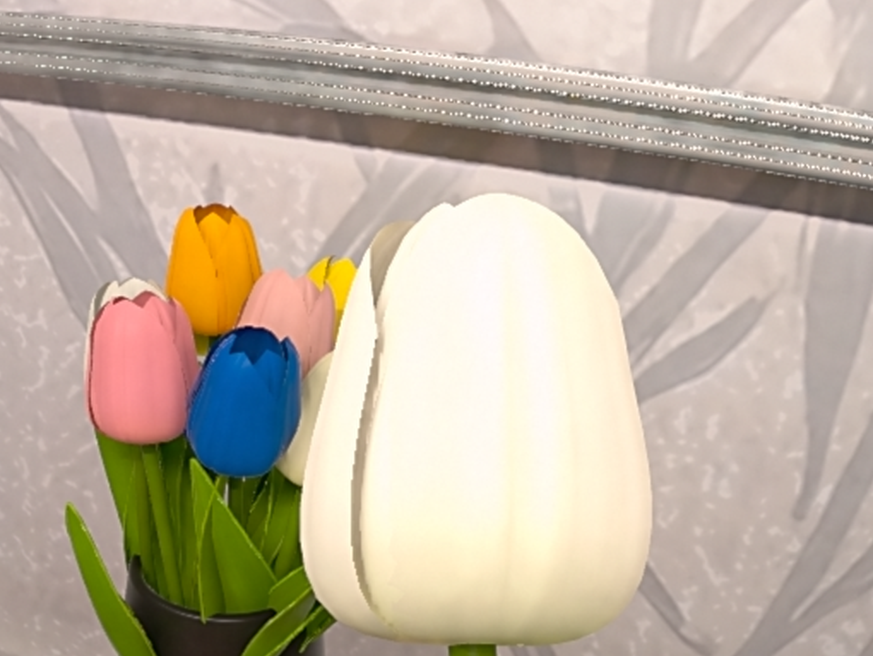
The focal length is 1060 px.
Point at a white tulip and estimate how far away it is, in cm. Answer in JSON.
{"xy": [413, 473], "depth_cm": 8.7}
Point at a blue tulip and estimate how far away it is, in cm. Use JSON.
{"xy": [233, 411], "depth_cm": 28.9}
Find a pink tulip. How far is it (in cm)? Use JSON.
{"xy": [132, 334], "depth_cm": 29.5}
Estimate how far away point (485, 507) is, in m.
0.083
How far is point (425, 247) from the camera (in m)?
0.099
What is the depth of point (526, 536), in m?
0.084
